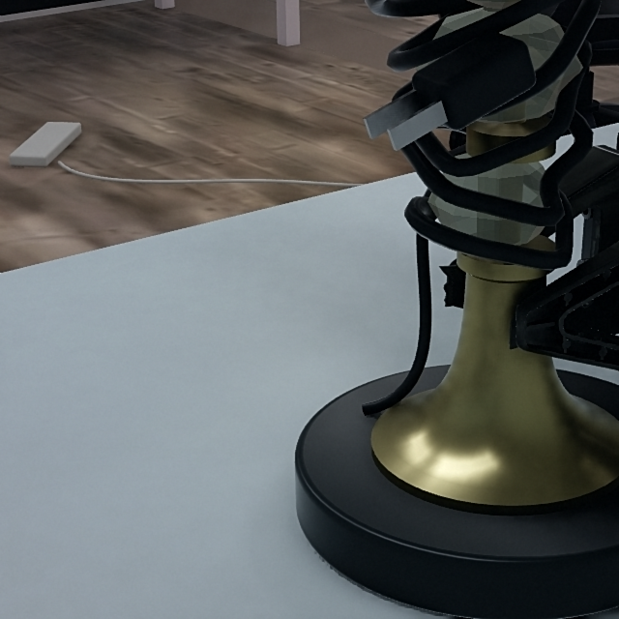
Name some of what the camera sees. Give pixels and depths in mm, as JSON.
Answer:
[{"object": "table lamp", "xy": [386, 462], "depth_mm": 449}]

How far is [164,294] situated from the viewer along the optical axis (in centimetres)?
64.2

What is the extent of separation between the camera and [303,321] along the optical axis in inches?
24.06

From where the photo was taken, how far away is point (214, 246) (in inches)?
27.40

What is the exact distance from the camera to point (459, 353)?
1.467 ft

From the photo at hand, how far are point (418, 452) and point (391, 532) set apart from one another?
0.035 metres

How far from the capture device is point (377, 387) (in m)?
0.506

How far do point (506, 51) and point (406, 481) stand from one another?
137mm

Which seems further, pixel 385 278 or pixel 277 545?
pixel 385 278

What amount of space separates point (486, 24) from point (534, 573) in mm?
150

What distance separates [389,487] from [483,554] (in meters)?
0.045

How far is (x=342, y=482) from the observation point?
17.57 inches

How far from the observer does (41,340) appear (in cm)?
59.8

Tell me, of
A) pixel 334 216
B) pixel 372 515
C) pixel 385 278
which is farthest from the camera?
pixel 334 216

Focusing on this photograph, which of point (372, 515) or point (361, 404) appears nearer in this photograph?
point (372, 515)

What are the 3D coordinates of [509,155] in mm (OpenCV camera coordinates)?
(56, -43, 406)

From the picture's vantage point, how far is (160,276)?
66.2 cm

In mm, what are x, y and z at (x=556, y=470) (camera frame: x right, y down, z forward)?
(73, 48, 434)
